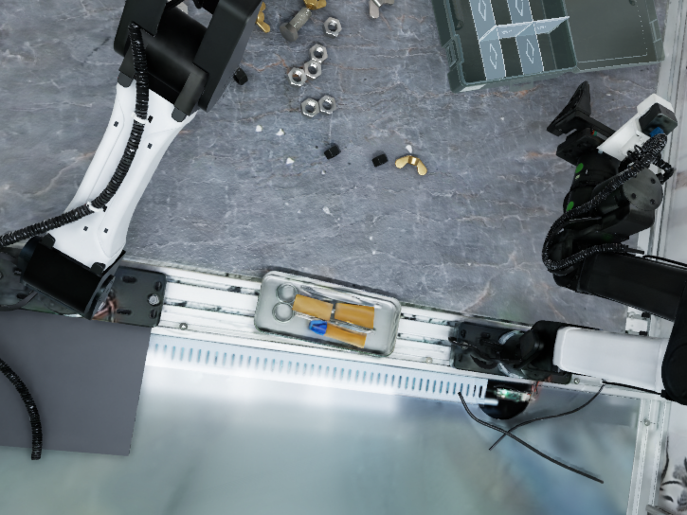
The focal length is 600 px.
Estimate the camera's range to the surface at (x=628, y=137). 75.7 centimetres or so.
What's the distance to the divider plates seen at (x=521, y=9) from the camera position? About 91.3 centimetres.
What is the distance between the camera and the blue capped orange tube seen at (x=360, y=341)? It's roughly 84.9 centimetres from the lens.
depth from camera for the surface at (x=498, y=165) Roughly 93.2 centimetres.
